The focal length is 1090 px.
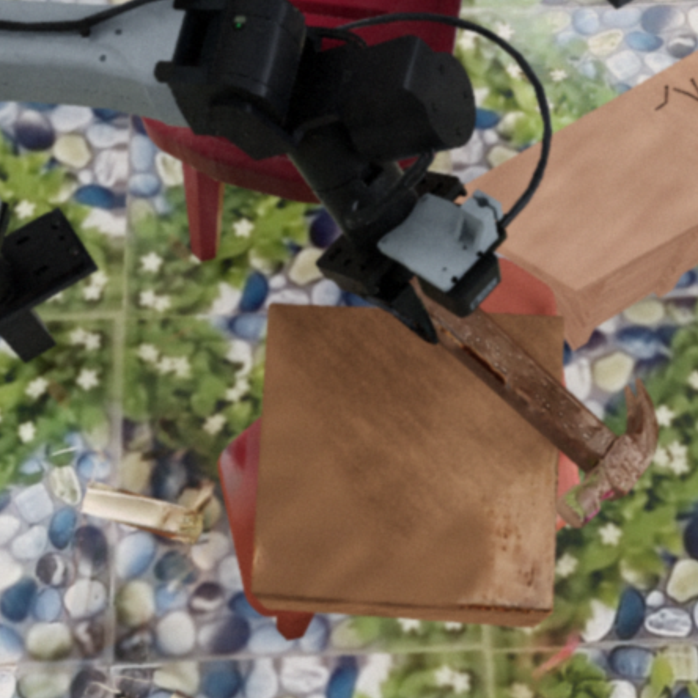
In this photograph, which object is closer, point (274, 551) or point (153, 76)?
point (153, 76)

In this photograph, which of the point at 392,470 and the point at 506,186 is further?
the point at 506,186

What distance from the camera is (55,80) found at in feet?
2.217

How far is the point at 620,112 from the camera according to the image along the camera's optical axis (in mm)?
1104

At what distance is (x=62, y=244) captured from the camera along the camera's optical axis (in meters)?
1.130

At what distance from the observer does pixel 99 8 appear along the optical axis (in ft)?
2.191

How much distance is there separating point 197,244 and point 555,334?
0.536 meters

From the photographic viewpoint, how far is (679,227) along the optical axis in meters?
1.058

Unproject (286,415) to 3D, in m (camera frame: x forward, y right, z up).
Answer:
(0.850, -0.048, -0.052)

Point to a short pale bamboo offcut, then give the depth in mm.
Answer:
[157, 510], 1183 mm

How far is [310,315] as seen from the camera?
878mm

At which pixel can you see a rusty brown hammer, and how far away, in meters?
[598,451], 0.793 meters

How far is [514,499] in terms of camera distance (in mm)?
821

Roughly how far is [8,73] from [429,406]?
1.260ft

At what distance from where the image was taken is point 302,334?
873mm

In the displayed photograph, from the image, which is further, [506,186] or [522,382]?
[506,186]

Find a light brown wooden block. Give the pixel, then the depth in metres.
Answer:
[626, 205], 1.068 metres

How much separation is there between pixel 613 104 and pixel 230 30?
576 mm

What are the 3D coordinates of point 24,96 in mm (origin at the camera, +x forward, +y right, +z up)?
(702, -205, 159)

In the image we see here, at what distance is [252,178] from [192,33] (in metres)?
0.335
